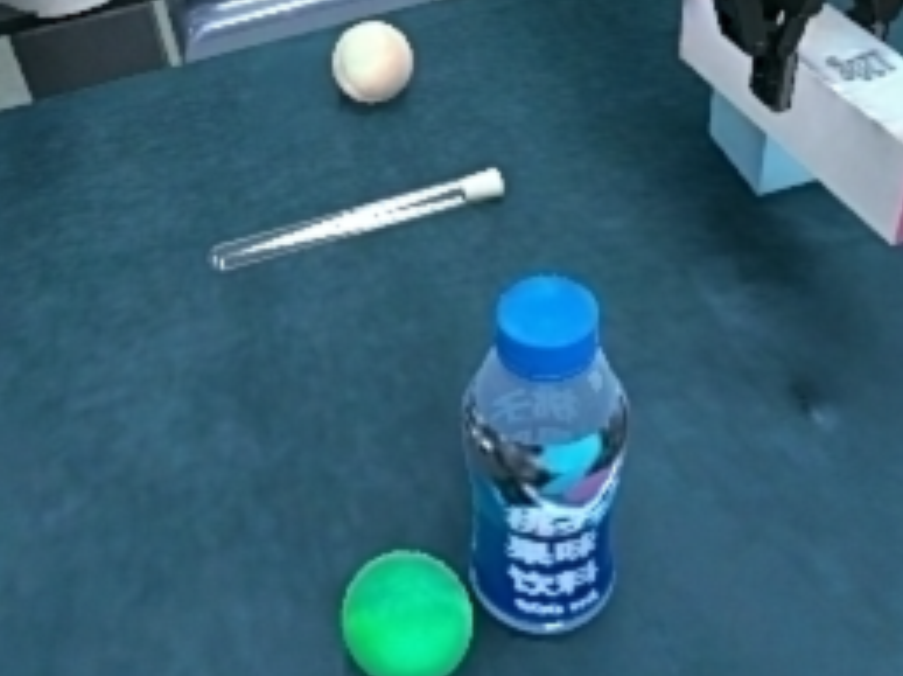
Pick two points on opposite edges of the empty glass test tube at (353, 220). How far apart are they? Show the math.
True span ~ 19.8 cm
Opposite edges: (210, 261), (482, 185)
Span in pixels = sqrt((482 - 210)**2 + (261 - 185)**2) = 282 px
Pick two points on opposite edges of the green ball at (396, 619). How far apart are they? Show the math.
True span ~ 5.9 cm
Opposite edges: (343, 619), (471, 619)
Span in pixels = 471 - 343 = 128 px
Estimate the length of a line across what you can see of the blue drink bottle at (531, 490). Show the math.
True span ~ 6.0 cm
Opposite edges: (472, 490), (616, 490)
Span in pixels = 616 - 472 = 144 px
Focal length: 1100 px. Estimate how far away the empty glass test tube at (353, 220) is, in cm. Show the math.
Depth = focal length * true span / span in pixels = 1100 * 19.8 / 282 = 77.2 cm
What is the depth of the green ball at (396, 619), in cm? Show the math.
Depth = focal length * true span / span in pixels = 1100 * 5.9 / 128 = 50.7 cm
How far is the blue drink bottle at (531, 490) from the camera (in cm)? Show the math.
Depth = focal length * true span / span in pixels = 1100 * 6.0 / 144 = 45.8 cm
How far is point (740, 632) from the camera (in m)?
0.53
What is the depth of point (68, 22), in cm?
108.8
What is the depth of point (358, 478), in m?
0.63
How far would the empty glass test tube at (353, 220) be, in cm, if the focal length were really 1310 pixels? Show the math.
Depth = focal length * true span / span in pixels = 1310 * 19.8 / 282 = 92.0 cm
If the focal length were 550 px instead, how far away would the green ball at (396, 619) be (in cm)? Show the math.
Depth = focal length * true span / span in pixels = 550 * 5.9 / 128 = 25.4 cm
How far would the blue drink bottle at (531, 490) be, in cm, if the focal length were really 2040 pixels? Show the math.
Depth = focal length * true span / span in pixels = 2040 * 6.0 / 144 = 85.0 cm
